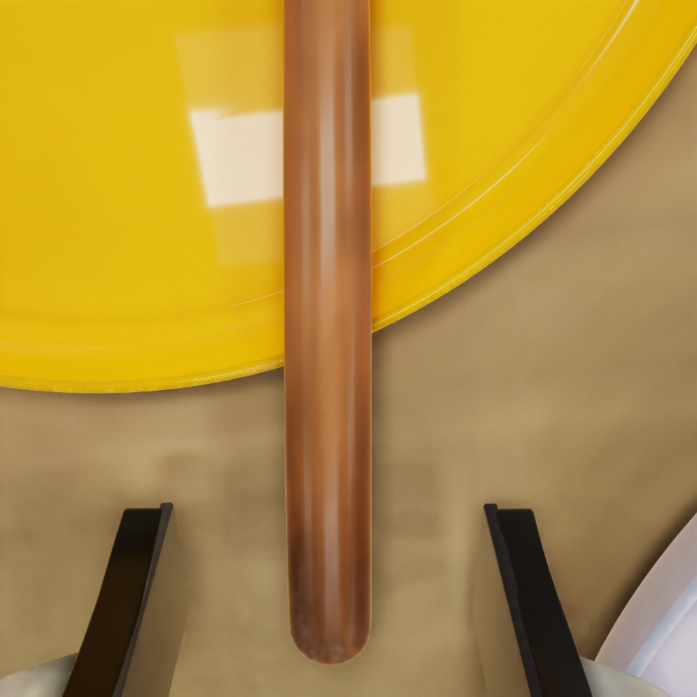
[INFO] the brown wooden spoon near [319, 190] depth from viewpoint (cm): 9
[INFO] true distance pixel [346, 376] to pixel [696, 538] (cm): 6
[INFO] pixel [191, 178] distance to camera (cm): 10
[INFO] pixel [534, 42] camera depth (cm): 10
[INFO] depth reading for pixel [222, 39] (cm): 10
